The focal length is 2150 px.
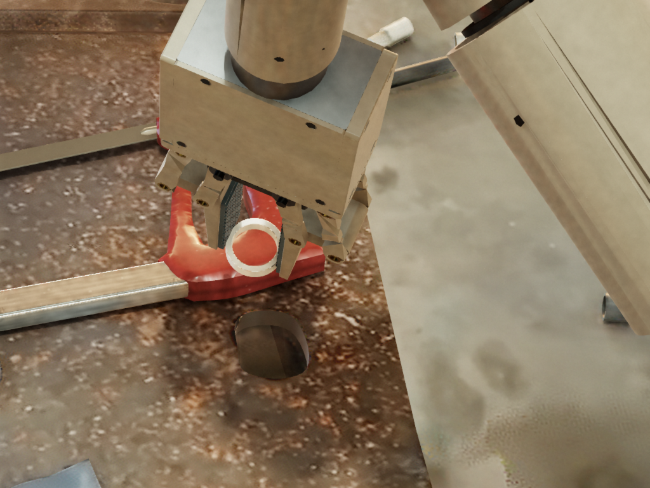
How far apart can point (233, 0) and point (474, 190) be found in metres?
1.59

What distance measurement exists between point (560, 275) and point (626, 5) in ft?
5.15

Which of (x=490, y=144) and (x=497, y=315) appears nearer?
(x=497, y=315)

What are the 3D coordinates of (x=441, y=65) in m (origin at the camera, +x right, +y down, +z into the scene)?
(0.132, -0.203, 2.444)

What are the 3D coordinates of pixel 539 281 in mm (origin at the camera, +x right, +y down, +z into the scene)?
(222, 39, 2230)

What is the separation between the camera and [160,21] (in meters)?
1.20

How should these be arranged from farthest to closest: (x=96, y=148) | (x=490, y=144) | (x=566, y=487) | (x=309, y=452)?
(x=490, y=144) > (x=566, y=487) > (x=96, y=148) > (x=309, y=452)

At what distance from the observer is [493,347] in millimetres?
2156

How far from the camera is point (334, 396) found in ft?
3.33

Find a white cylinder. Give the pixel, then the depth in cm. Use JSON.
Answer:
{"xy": [393, 33], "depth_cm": 249.2}

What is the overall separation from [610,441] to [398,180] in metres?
0.42

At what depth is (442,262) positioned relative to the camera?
2243 millimetres

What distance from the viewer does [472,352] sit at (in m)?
2.15

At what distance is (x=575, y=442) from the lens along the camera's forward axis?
206.8 cm

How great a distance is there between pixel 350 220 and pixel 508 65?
0.827 ft

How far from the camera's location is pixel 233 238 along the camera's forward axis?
0.99 metres

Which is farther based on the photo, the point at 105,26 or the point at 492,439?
the point at 492,439

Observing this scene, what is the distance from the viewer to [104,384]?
1009 millimetres
